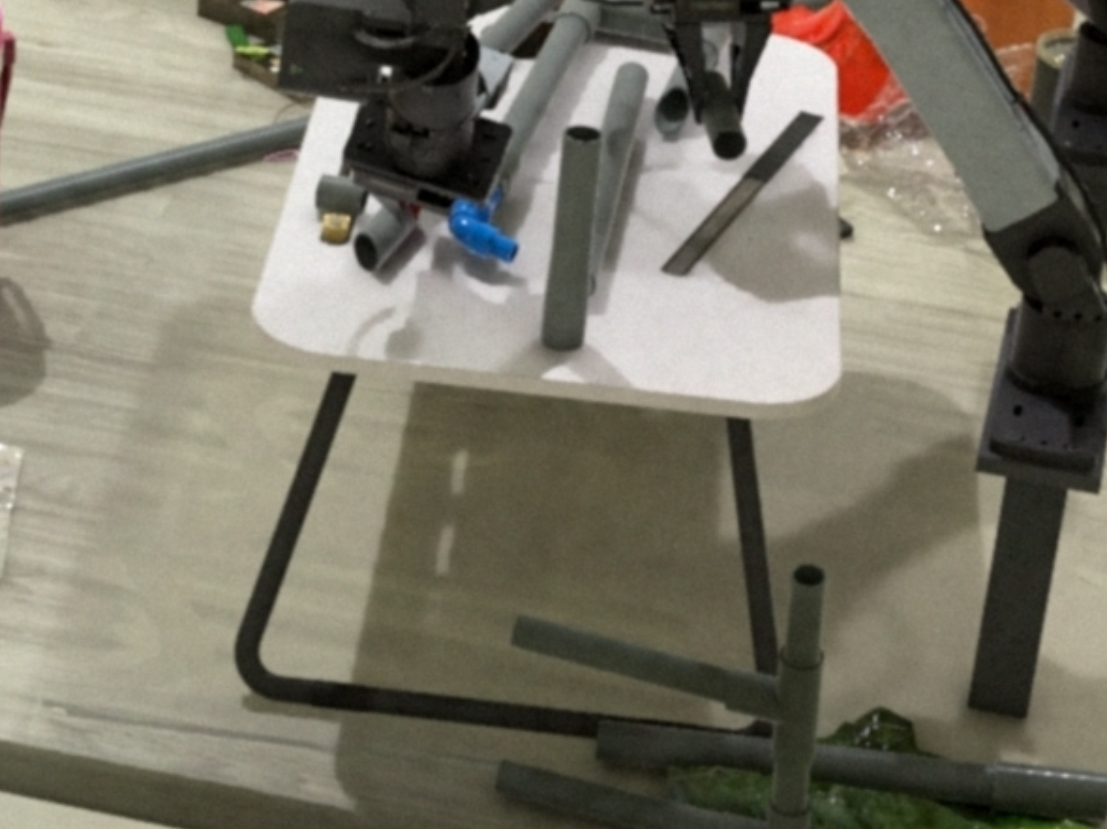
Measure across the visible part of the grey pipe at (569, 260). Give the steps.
Physical size ≈ 15.5 cm
Edges: (561, 351), (583, 125)
Size in the image = √((583 − 561)² + (351 − 125)²) = 227 px
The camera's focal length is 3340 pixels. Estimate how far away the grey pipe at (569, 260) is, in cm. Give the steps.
Distance = focal length × physical size ÷ size in the image = 3340 × 15.5 ÷ 227 = 228.1 cm
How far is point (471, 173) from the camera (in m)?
2.217
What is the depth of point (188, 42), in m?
3.211
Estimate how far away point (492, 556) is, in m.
2.446
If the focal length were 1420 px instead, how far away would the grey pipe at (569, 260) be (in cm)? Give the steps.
Distance = focal length × physical size ÷ size in the image = 1420 × 15.5 ÷ 227 = 97.0 cm
